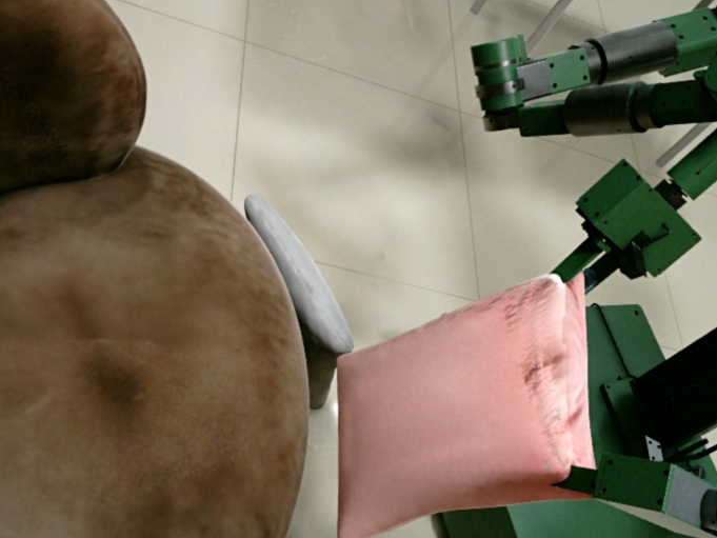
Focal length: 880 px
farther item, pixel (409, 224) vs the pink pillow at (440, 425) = pixel (409, 224)
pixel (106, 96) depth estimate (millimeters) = 1153
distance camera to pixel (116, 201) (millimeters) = 1240
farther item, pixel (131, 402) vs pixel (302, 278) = pixel (302, 278)
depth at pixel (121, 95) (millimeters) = 1166
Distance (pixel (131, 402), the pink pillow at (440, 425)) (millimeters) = 379
